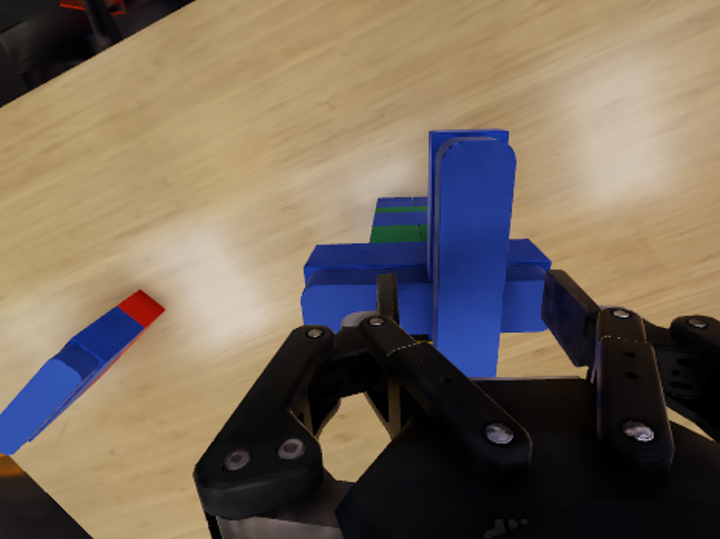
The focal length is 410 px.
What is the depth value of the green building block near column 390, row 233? 263 mm
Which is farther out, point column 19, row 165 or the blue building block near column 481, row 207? point column 19, row 165
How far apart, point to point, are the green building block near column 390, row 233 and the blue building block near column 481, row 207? 109 mm
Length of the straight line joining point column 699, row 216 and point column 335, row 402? 394 mm
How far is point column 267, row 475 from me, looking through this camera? 75 mm
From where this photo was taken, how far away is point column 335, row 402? 126 mm
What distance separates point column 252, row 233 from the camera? 392 mm
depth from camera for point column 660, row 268 371 mm
